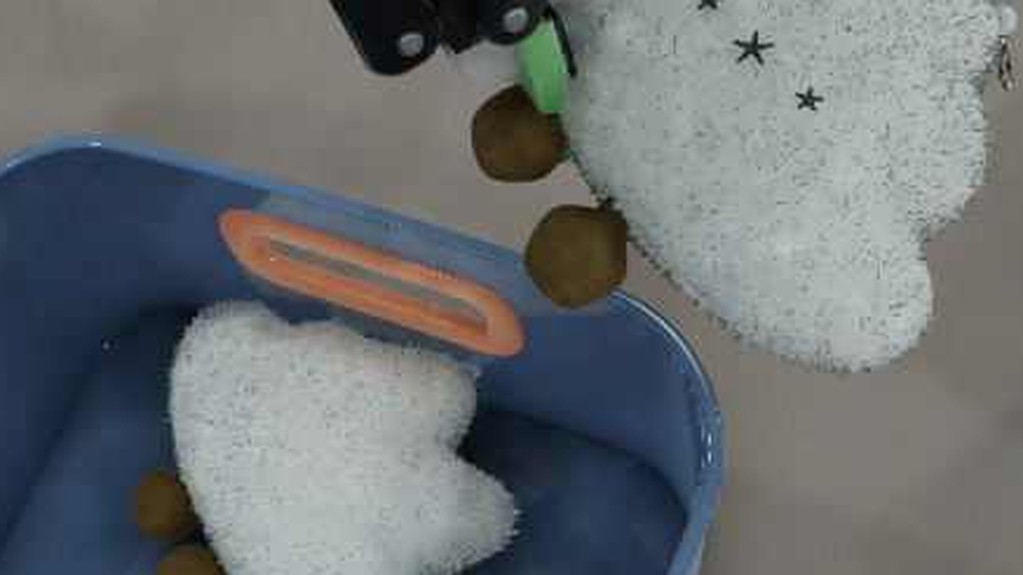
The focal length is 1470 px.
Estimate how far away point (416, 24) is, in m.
0.25
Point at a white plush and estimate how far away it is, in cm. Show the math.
Location: (341, 505)
Edges: (171, 442), (504, 548)
Size in pixels = sqrt((504 - 171)^2 + (548 - 442)^2) = 349 px
Real size: about 9.1 cm
Depth = focal length * real size / size in pixels = 1470 * 9.1 / 349 = 38.3 cm
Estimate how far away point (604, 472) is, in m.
0.39
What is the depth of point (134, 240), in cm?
40.4
